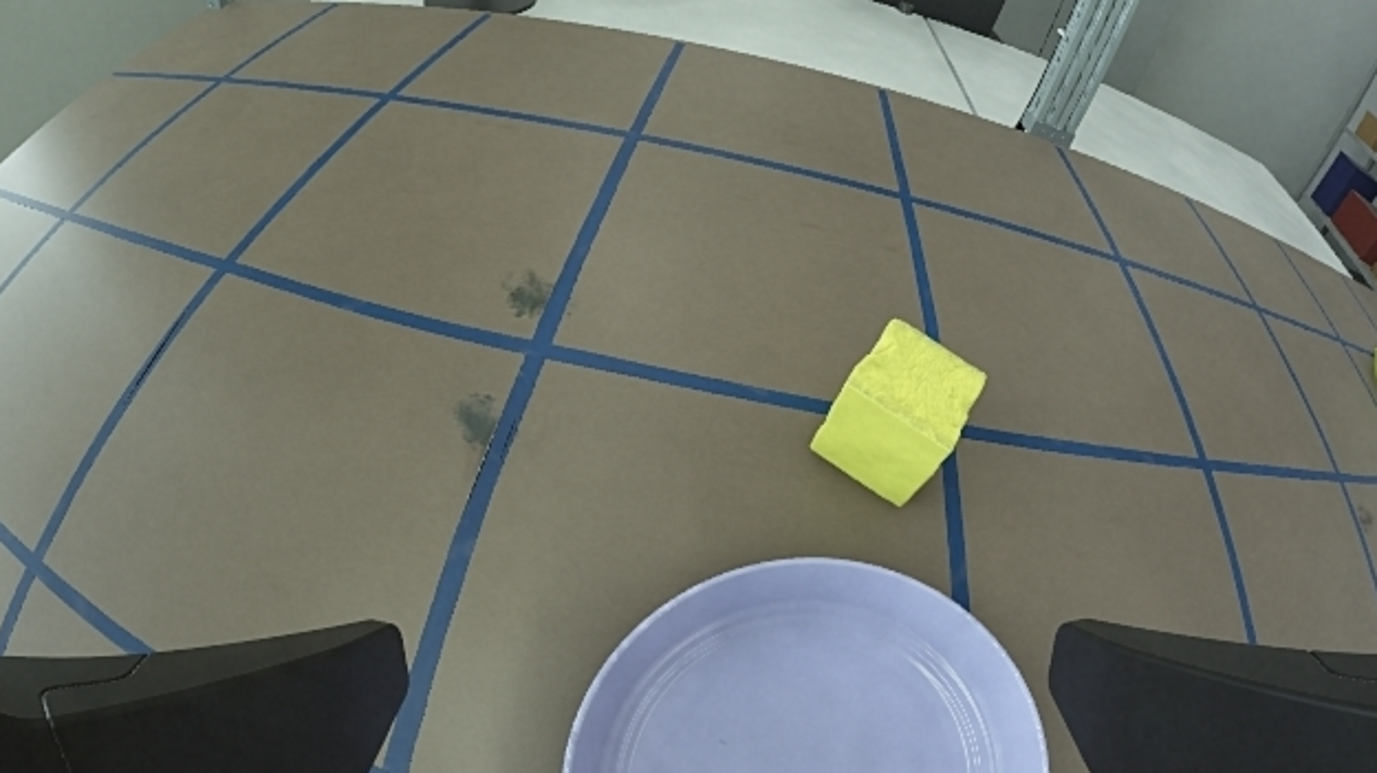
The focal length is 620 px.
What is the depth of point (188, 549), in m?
0.20
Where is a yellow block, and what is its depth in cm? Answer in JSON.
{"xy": [915, 412], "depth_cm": 27.4}
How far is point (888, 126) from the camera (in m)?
0.61
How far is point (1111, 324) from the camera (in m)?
0.45
